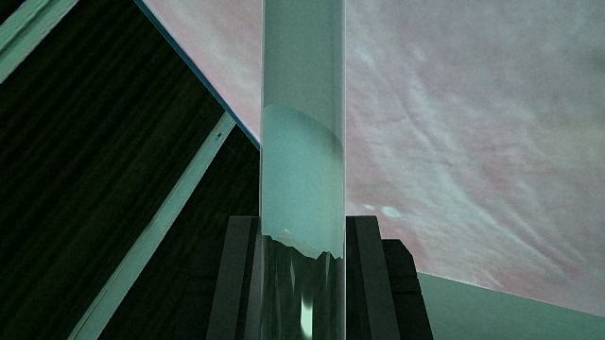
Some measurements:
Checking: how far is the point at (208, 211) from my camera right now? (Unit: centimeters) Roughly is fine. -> around 109 cm
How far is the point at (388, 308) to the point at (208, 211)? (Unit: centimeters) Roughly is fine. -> around 103 cm
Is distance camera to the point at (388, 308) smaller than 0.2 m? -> yes
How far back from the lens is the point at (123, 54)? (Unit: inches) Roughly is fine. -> around 33 in
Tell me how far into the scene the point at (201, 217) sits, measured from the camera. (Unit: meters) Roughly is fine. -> around 1.09 m
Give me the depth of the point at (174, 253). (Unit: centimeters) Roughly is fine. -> around 105 cm
